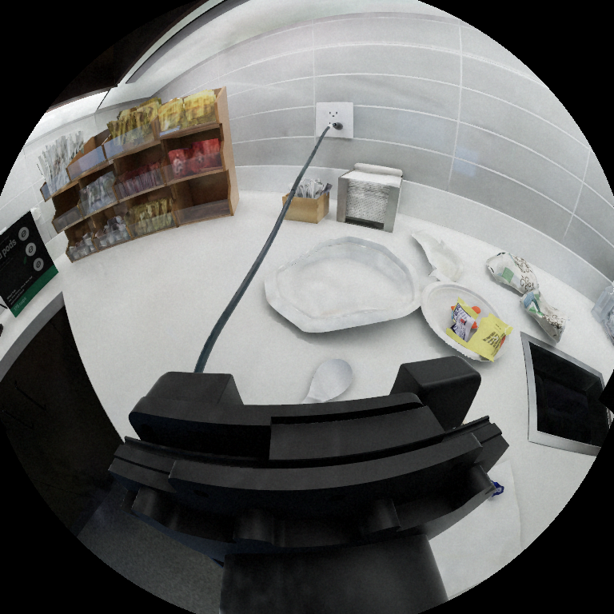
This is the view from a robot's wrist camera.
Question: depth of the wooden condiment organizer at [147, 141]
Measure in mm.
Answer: 355 millimetres.

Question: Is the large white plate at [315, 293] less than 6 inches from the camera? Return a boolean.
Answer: False

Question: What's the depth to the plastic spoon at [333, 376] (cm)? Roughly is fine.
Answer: 22 centimetres.

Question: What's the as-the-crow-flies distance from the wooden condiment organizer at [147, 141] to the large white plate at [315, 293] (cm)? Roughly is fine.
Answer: 58 centimetres.

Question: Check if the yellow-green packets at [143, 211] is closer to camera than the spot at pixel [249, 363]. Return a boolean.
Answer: False

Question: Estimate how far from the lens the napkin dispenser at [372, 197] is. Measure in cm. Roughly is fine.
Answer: 43 centimetres.

